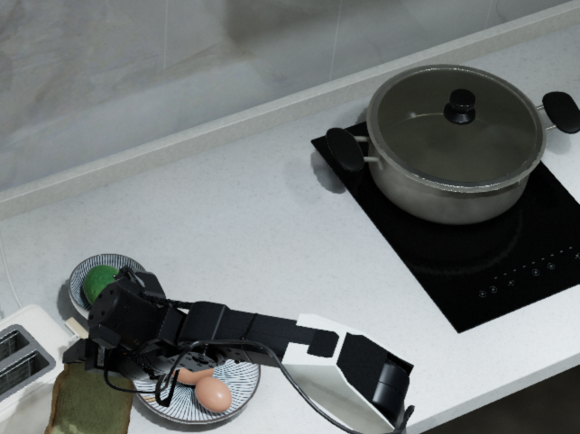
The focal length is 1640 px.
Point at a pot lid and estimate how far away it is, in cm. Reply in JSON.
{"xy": [458, 130], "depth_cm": 244.0}
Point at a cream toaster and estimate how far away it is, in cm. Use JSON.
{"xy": [7, 375], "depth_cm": 208.9}
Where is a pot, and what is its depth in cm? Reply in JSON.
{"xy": [421, 201], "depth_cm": 244.1}
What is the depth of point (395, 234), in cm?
245.8
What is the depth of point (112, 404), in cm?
198.6
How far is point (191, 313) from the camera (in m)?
1.763
